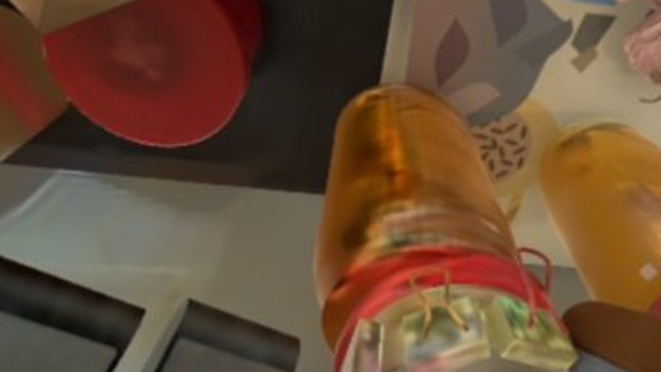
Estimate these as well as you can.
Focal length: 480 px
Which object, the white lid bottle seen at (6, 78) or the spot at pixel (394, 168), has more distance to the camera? white lid bottle seen at (6, 78)
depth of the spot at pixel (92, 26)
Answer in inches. 9.1
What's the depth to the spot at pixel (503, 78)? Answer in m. 0.231
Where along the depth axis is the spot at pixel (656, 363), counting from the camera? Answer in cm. 8.5
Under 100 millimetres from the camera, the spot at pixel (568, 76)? no
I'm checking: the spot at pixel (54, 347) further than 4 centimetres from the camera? yes
